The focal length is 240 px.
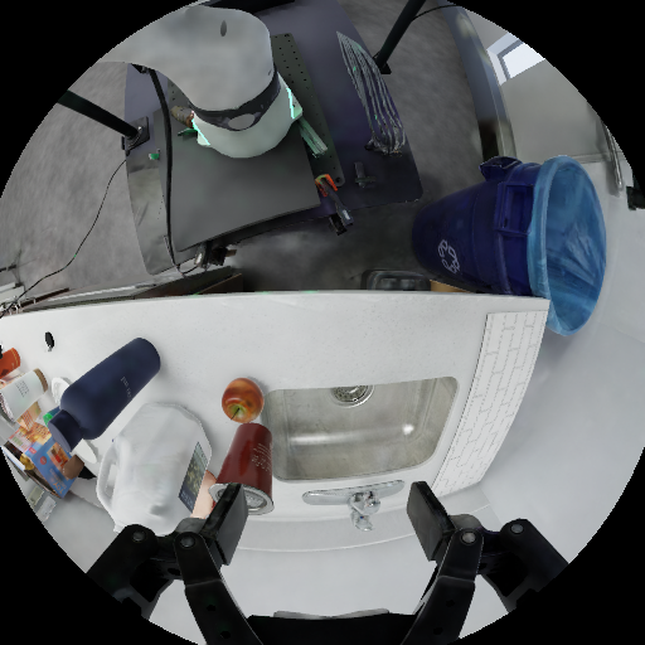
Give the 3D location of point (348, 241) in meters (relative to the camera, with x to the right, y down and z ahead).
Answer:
(0.129, -0.407, 1.142)

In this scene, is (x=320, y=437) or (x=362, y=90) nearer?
(x=362, y=90)

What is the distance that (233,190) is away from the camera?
0.330m

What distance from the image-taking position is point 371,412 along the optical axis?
582 millimetres

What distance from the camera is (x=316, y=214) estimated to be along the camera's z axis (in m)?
0.408

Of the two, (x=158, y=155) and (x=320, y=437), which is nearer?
(x=158, y=155)

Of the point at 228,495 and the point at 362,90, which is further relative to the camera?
the point at 362,90

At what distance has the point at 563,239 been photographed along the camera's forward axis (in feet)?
1.864

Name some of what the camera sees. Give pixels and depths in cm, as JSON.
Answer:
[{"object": "blue bin", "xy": [552, 247], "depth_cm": 63.3}, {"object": "white brick pattern mat", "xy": [491, 377], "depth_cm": 39.8}, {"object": "tumbler", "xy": [237, 462], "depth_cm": 28.1}, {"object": "white plastic jug", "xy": [174, 460], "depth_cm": 25.9}, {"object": "dark blue bottle", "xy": [88, 392], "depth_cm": 16.9}, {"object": "red apple", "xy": [245, 408], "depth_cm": 30.8}]

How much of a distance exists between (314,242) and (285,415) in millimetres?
848

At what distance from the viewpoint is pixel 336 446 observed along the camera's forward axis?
1.873ft

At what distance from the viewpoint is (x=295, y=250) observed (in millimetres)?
1133

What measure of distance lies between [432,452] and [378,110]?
78.6 centimetres

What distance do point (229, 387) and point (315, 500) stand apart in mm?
377

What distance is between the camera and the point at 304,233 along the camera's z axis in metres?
1.112

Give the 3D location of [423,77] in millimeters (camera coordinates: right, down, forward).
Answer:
(643, -1553, 826)

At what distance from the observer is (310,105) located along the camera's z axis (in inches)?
12.72

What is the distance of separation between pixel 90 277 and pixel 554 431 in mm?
2468
